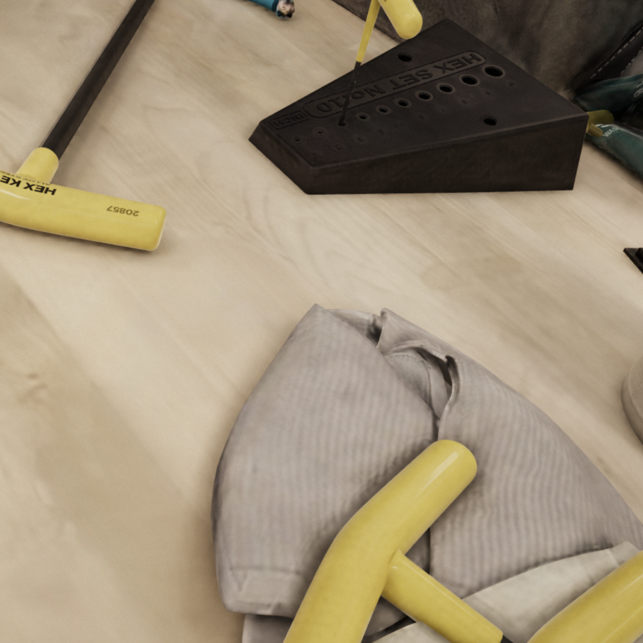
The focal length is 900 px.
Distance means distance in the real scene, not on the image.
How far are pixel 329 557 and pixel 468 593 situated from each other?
0.169 ft

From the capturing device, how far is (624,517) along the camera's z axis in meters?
0.35

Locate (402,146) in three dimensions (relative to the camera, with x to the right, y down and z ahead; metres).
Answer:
(0.046, -0.099, 0.514)

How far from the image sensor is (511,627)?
28.5 centimetres

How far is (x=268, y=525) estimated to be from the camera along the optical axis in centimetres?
29.3

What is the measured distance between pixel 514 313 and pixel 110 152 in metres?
0.23

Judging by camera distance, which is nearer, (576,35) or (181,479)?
(181,479)

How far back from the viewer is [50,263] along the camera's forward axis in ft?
1.28

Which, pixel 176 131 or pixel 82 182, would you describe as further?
pixel 176 131

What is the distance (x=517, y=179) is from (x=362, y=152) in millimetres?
116

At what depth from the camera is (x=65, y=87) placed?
0.51 m

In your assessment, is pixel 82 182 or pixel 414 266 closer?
pixel 82 182

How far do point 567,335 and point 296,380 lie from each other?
18.3 cm

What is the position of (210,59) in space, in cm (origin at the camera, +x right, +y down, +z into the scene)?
(-7.2, -16.9, 58.4)

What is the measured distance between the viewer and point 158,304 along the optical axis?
39.2cm

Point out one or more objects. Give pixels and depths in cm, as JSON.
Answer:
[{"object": "crumpled dark teal fabric", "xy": [631, 150], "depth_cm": 62.9}, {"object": "black hex key holder", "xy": [517, 126], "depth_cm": 54.6}]

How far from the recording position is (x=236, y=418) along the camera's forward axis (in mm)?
341

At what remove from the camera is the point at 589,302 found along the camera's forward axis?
49.7 cm
